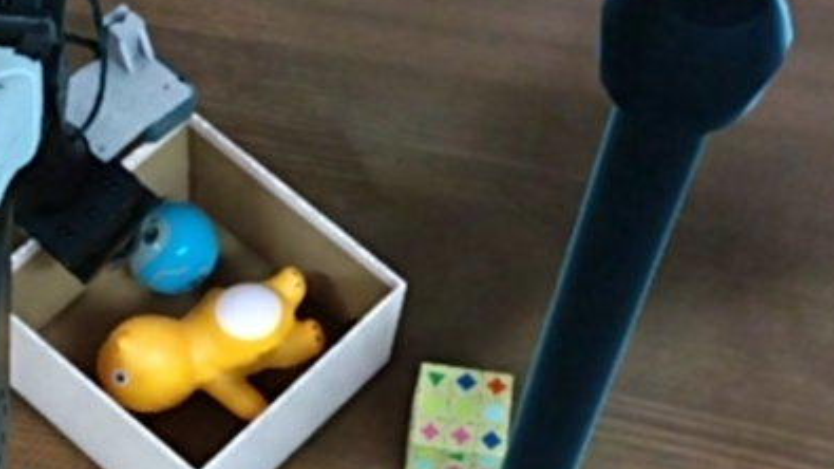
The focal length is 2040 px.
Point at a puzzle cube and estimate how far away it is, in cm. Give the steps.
Pixel: (442, 453)
Endpoints: (409, 422), (506, 435)
Apparent span = √((506 - 409)² + (435 - 422)²) = 98 px
True span ≈ 5.9 cm
Distance = focal length × true span / apparent span = 2040 × 5.9 / 98 = 122.8 cm
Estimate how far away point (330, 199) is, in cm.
137.0
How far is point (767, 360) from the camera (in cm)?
131.5
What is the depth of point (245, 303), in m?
1.245
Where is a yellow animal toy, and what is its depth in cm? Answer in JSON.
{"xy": [241, 320], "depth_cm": 124.2}
